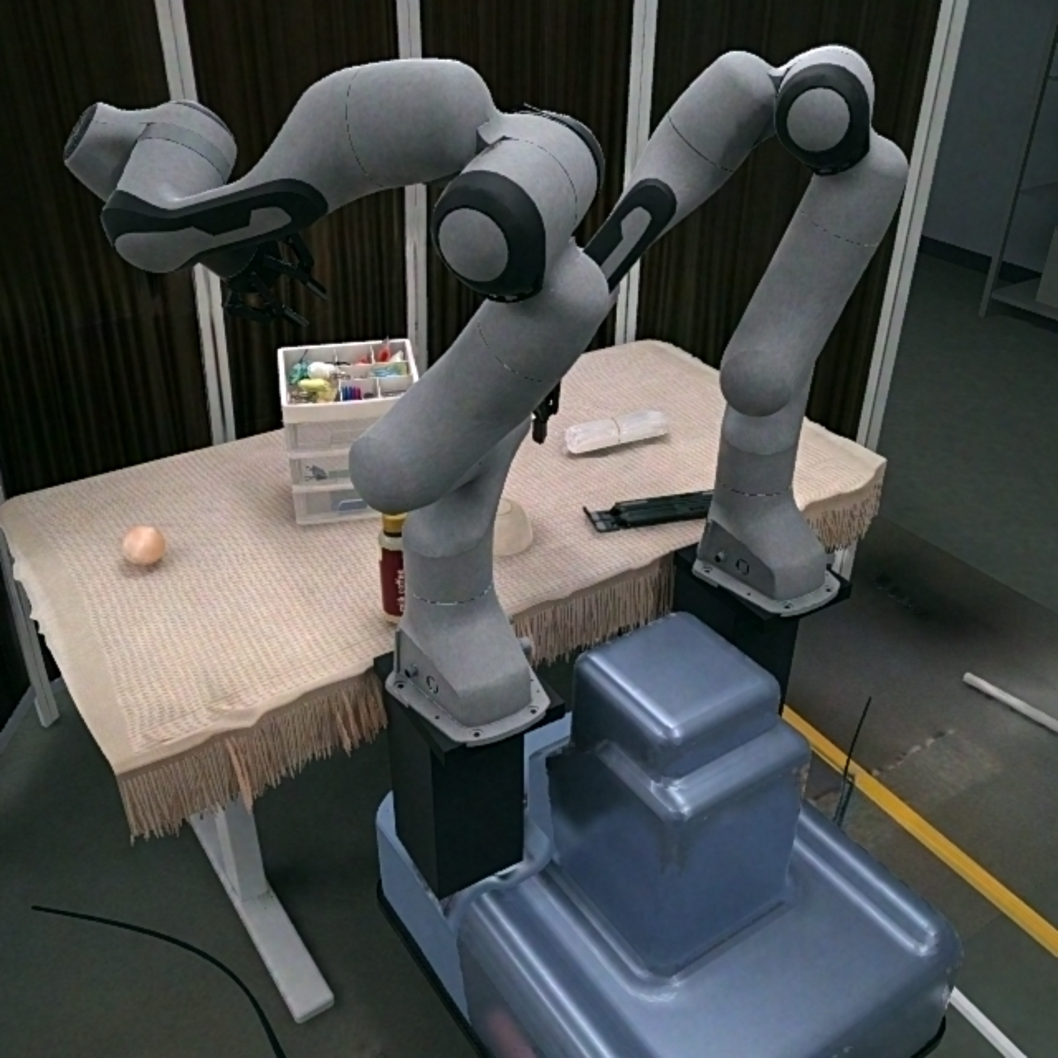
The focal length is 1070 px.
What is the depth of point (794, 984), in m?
1.43
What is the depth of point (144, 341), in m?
2.17
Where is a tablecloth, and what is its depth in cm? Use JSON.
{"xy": [240, 546], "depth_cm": 167.3}
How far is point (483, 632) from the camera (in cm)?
130.2
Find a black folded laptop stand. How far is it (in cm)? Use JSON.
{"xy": [638, 518], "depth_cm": 171.7}
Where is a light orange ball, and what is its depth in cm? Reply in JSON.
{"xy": [136, 548], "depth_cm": 158.9}
